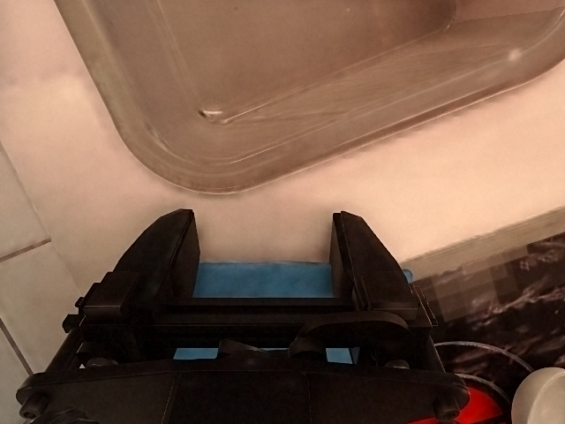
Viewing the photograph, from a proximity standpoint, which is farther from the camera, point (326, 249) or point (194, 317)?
point (326, 249)

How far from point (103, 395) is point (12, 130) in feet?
0.377

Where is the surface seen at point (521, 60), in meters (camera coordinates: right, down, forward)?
(0.082, -0.052, 0.118)

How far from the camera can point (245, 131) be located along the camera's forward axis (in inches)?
6.40

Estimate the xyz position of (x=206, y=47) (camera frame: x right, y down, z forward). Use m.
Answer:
(-0.041, -0.089, 0.186)

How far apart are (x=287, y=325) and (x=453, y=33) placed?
16.7 centimetres

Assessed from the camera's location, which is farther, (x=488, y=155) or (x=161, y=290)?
(x=488, y=155)

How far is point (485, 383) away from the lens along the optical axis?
0.479ft

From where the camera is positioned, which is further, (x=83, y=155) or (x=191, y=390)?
(x=83, y=155)

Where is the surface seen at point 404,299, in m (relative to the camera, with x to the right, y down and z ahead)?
(0.031, 0.022, 0.087)

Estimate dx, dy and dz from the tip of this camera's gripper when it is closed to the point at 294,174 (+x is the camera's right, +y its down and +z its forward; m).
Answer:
(0.013, -0.023, 0.001)

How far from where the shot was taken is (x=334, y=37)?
0.183m

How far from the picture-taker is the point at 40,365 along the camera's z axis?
120 millimetres

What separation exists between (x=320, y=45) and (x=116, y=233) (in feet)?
0.457

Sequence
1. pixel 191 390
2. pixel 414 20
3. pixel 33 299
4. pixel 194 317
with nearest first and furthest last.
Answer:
1. pixel 191 390
2. pixel 194 317
3. pixel 33 299
4. pixel 414 20

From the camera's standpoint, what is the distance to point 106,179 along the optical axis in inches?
5.43

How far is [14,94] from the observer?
132mm

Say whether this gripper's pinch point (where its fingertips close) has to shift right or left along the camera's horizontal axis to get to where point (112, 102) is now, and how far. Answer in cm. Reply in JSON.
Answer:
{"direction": "left", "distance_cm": 5.4}

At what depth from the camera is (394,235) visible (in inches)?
5.45

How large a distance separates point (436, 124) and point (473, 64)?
23 mm

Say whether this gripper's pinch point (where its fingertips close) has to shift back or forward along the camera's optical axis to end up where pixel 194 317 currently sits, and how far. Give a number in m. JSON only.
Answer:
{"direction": "back", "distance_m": 0.040}

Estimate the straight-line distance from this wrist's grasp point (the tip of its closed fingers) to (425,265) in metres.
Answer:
0.067

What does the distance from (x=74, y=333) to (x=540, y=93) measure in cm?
17.1

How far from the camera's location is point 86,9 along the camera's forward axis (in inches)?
4.74

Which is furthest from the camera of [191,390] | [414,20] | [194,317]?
[414,20]

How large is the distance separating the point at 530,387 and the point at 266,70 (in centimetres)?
18.6

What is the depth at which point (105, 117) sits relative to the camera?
0.133 m
